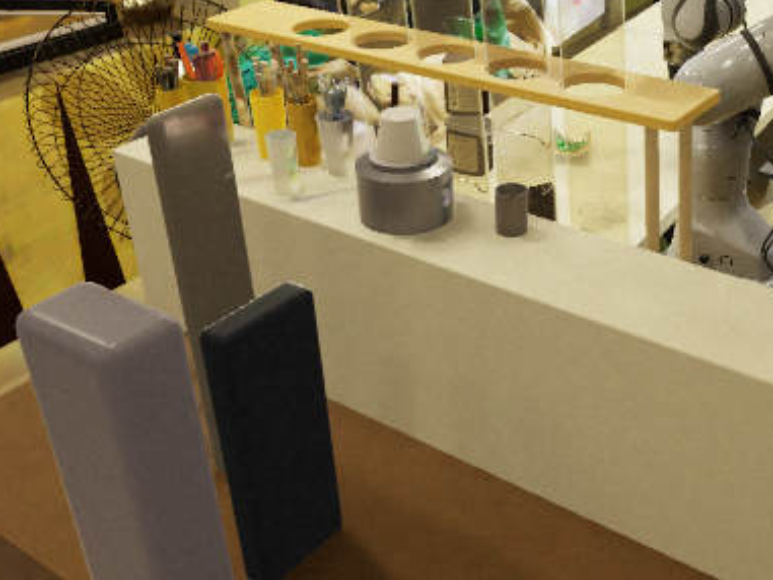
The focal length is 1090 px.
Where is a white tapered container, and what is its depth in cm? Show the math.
Location: (394, 149)
Endpoints: (402, 105), (402, 164)
Size in the image = 164 - 105 = 59 px
True size ≈ 8.7 cm
Depth = focal length * true size / size in the image = 1090 * 8.7 / 59 = 160.7 cm
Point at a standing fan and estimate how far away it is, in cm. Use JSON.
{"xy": [94, 102], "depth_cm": 250.8}
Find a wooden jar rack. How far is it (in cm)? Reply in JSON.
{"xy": [268, 19], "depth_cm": 189.7}
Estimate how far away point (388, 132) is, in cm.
152.2
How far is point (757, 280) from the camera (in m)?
1.848
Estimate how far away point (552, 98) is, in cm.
155.6
